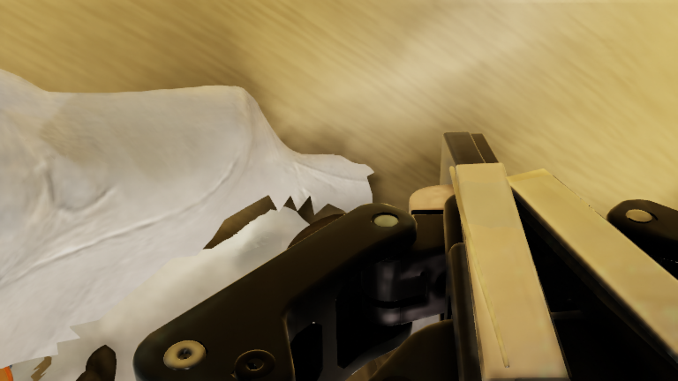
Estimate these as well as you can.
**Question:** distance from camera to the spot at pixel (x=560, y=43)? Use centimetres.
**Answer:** Estimated at 21.6 cm.

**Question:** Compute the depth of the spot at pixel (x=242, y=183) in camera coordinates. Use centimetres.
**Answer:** Estimated at 19.4 cm.

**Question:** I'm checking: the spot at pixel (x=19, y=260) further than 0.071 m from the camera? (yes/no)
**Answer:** Yes

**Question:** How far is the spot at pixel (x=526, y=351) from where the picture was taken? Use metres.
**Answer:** 0.077 m.

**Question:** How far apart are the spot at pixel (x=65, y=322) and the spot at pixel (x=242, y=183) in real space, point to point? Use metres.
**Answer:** Close to 0.074 m.

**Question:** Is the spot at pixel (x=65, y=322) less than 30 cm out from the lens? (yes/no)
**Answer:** Yes

